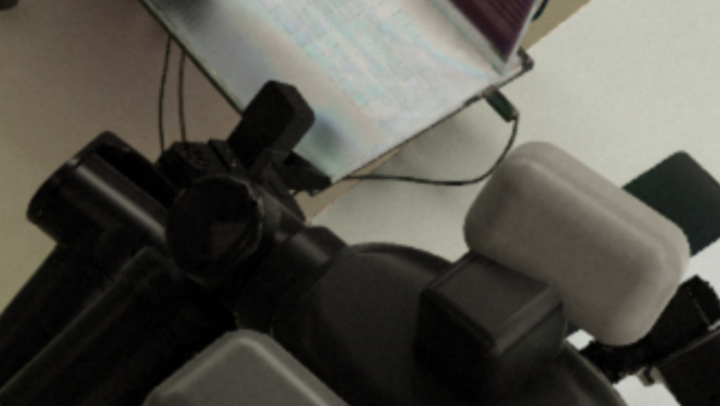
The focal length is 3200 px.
Prompt: If you measured straight from the spot at <644, 145> to the spot at <42, 348> with a ruler, what would you get? Answer in m. Digits only.
Response: 0.91

Prompt: What is the Euclidean distance between the spot at <452, 317> and the spot at <583, 57>? Answer in m. Digits only.
Response: 1.11

Prompt: Compute the norm of the vector from the spot at <330, 77> to the spot at <300, 5>. Answer in m. Digits only.
Response: 0.09

